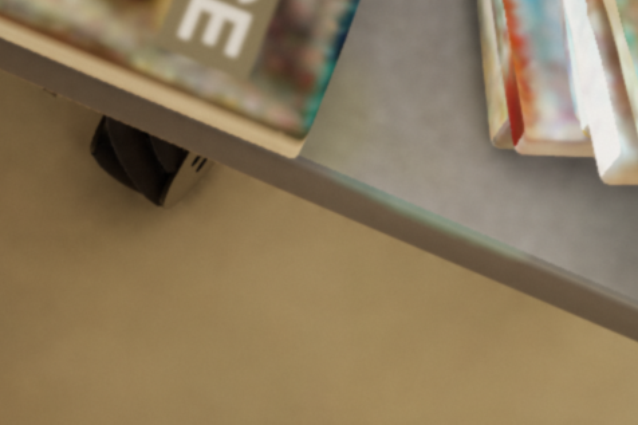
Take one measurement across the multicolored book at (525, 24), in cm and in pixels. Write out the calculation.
Physical size ≈ 2.7 cm
Edge pixels: (494, 31), (558, 17)
Size in pixels = sqrt((558 - 494)^2 + (31 - 17)^2) = 66 px
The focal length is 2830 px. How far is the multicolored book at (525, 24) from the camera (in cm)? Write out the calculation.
Distance from the camera = focal length * physical size / size in pixels = 2830 * 2.7 / 66 = 115.8 cm
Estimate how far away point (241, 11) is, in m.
1.130
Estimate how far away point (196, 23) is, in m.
1.122
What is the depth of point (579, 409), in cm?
202.7
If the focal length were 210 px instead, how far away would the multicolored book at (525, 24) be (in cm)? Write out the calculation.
Distance from the camera = focal length * physical size / size in pixels = 210 * 2.7 / 66 = 8.6 cm
